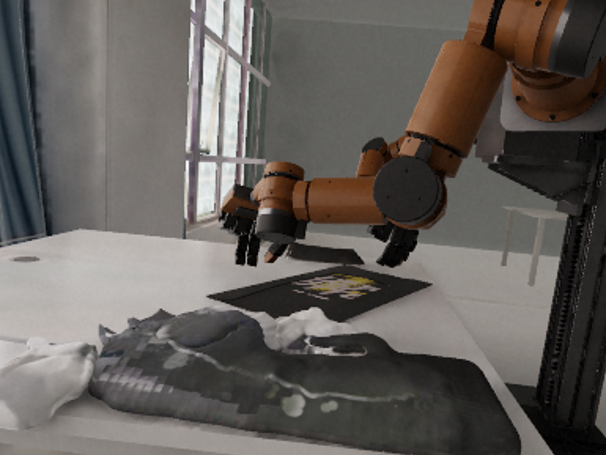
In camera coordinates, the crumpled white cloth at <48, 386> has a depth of 55.5 cm.
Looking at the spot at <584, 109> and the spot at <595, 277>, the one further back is the spot at <595, 277>.
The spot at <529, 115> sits 97.0 cm from the camera.
